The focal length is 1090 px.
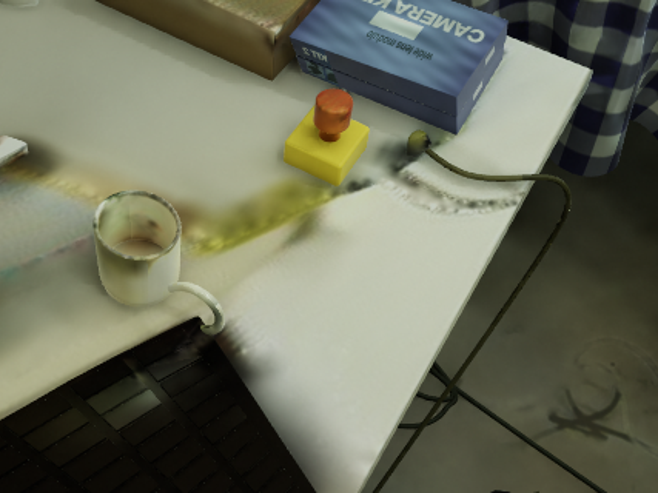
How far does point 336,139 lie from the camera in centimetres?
114.4

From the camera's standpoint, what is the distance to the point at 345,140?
1149 millimetres

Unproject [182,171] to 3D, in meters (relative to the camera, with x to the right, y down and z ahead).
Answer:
(-0.153, -0.078, 1.143)

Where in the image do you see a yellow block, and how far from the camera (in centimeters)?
[336,144], 114.5 centimeters

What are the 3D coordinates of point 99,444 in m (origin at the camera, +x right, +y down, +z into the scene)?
(-0.195, 0.168, 0.930)

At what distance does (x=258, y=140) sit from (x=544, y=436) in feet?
2.980

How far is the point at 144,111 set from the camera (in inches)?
46.87

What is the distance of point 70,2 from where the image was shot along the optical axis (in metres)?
1.287

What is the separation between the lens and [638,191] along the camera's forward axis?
2.205 metres

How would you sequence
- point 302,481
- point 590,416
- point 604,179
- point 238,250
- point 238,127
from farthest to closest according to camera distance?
1. point 604,179
2. point 590,416
3. point 238,127
4. point 238,250
5. point 302,481

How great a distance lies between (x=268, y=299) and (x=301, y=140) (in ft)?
0.614

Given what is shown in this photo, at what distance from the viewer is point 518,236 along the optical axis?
2105 mm

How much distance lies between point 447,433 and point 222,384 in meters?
0.916

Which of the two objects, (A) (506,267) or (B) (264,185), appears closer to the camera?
(B) (264,185)

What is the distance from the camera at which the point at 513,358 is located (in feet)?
6.342

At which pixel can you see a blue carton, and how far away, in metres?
[370, 34], 1.206 metres

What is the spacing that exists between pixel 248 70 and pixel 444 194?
273mm

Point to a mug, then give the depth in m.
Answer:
(127, 258), 0.972 m

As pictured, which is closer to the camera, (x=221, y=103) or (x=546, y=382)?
(x=221, y=103)

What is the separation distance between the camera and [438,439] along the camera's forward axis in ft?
5.973
